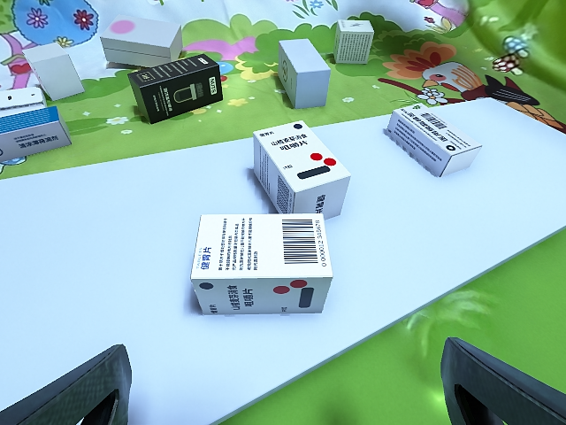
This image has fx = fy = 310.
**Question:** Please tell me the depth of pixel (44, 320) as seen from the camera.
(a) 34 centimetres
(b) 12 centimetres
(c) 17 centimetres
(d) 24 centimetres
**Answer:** c

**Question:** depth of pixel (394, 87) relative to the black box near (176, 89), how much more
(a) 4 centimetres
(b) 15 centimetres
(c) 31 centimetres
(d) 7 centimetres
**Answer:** d

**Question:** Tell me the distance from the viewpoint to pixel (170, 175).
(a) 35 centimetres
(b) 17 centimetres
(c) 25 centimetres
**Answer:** c

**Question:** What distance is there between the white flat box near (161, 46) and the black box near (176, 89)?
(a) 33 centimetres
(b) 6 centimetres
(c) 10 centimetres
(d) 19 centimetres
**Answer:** c

